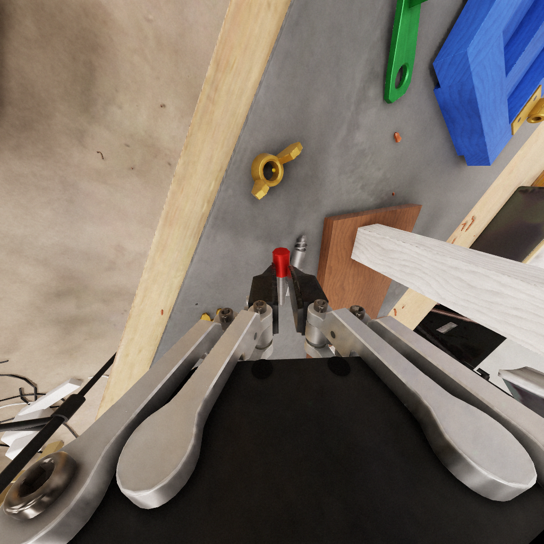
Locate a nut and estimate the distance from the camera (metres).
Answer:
(277, 166), 0.123 metres

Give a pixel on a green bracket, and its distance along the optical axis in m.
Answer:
(398,58), 0.125 m

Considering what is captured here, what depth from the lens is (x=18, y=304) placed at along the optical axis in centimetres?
66.8

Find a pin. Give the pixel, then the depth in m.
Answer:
[281, 269], 0.125 m

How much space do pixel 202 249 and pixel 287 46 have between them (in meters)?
0.14

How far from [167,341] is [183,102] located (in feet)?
2.70

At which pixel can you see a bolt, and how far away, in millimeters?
(302, 243), 165 millimeters

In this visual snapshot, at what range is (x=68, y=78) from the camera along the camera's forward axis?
488 millimetres

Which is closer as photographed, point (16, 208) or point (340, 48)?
point (340, 48)

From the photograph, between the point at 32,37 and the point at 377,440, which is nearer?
the point at 377,440

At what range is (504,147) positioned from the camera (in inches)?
10.22

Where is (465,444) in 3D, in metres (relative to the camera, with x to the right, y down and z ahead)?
(0.030, 0.027, 0.027)

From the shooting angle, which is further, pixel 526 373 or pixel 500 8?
pixel 526 373

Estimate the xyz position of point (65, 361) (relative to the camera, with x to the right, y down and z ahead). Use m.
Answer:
(-1.007, 0.437, 0.840)

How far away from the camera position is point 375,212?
0.612ft

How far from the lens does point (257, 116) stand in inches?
4.46

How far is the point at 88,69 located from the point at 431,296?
0.96 meters

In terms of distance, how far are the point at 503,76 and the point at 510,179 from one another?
0.995ft

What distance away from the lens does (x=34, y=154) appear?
1.714ft

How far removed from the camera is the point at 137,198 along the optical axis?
2.202ft

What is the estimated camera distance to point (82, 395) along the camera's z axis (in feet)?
1.64
